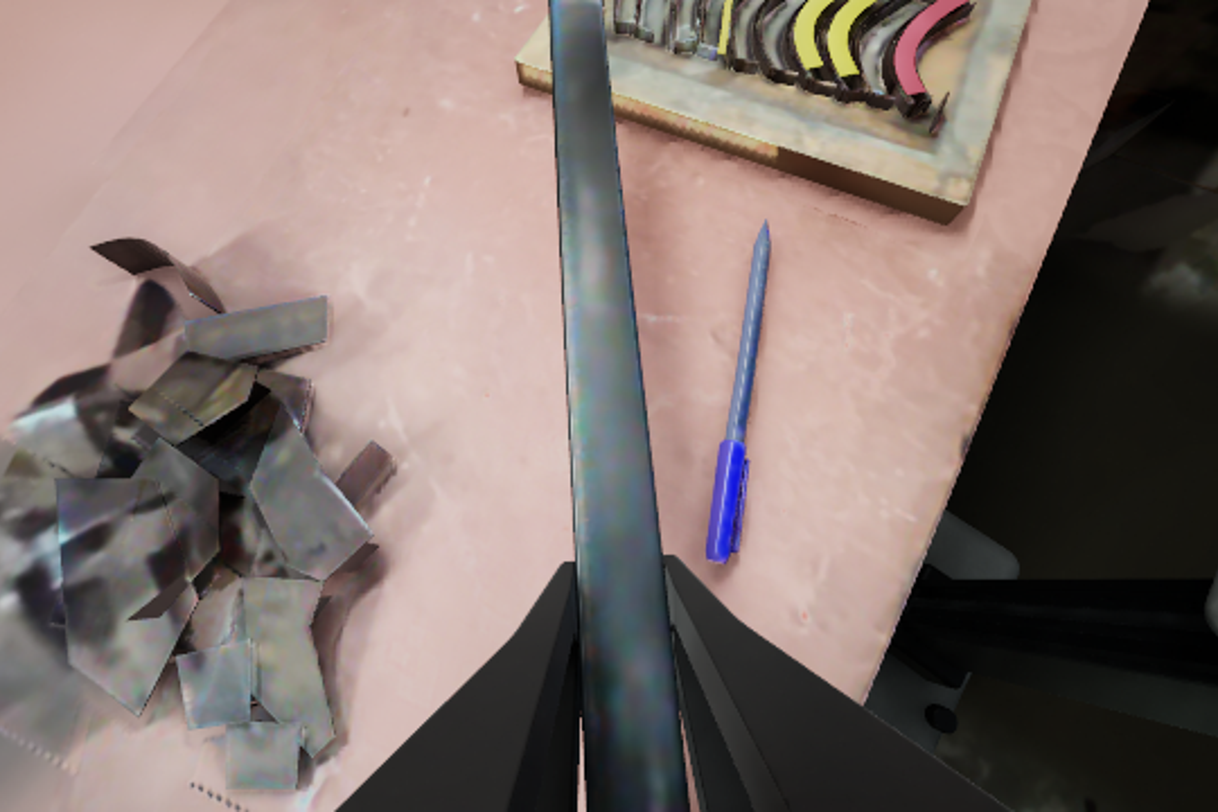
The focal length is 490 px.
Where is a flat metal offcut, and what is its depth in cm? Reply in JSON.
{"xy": [276, 758], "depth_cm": 15.7}
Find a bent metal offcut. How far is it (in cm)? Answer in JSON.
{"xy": [136, 251], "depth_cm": 22.1}
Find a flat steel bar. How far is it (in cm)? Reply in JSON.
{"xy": [612, 463], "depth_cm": 11.4}
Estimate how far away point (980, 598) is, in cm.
70.8
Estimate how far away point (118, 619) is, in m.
0.162
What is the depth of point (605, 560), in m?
0.107
